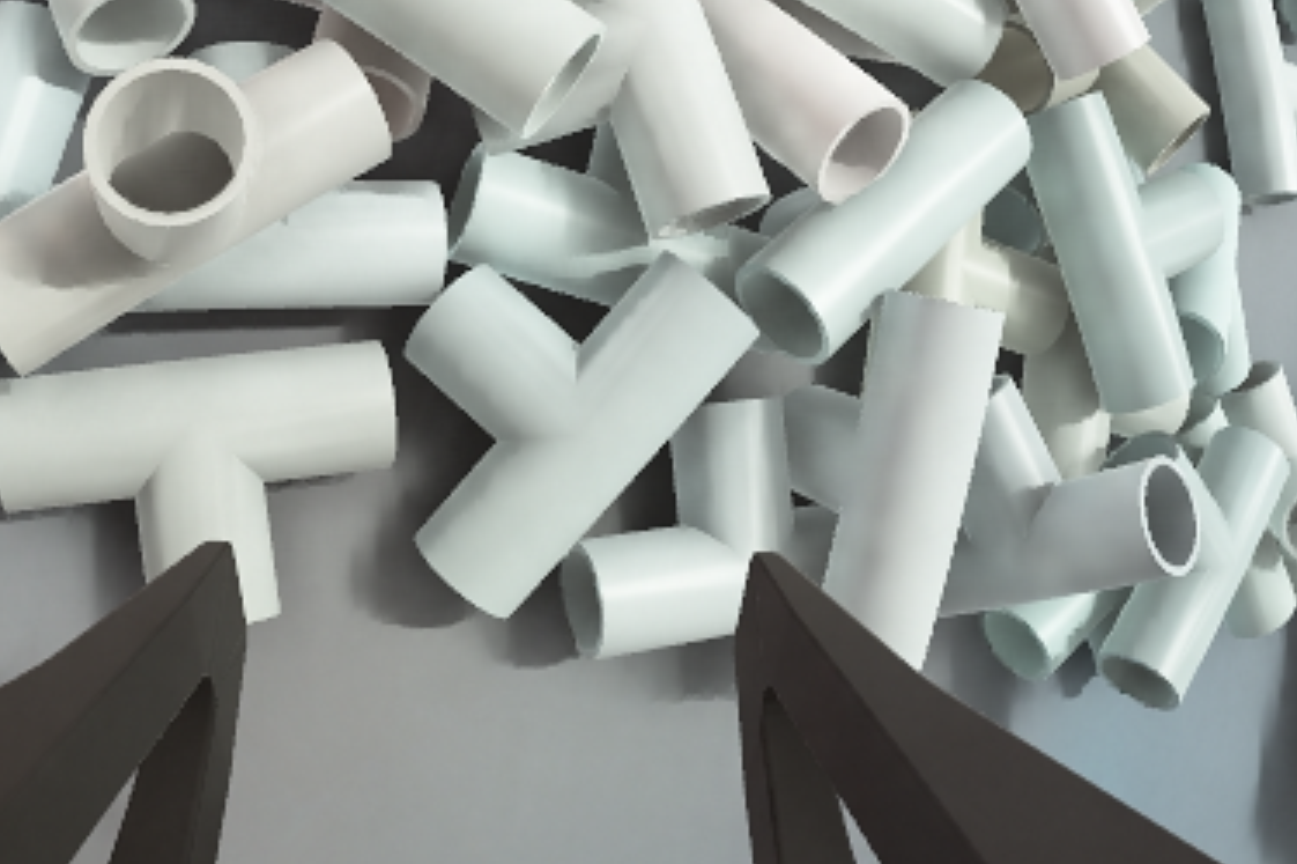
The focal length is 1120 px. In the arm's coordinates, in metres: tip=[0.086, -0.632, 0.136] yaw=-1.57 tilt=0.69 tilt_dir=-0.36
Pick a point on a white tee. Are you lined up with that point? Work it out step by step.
White tee: pixel (293, 411)
Spot straight below the gripper: (348, 538)
Error right in the picture: about -0.014 m
Error up in the picture: about 0.024 m
Picture right, in the arm's axes = (cos(yaw), sin(yaw)) = (cos(-1.57), sin(-1.57)) = (0.001, -1.000)
Picture up, in the arm's axes = (-sin(yaw), cos(yaw)) = (1.000, 0.001)
Move = error right * picture right + error up * picture up = -0.014 * (0.001, -1.000) + 0.024 * (1.000, 0.001) = (0.024, 0.014) m
New position = tip + move = (0.086, -0.632) + (0.024, 0.014) = (0.110, -0.618) m
Length of the move = sqrt(0.024^2 + 0.014^2) = 0.028 m
Lined up (within 0.02 m)? 0.028 >= 0.02, so no
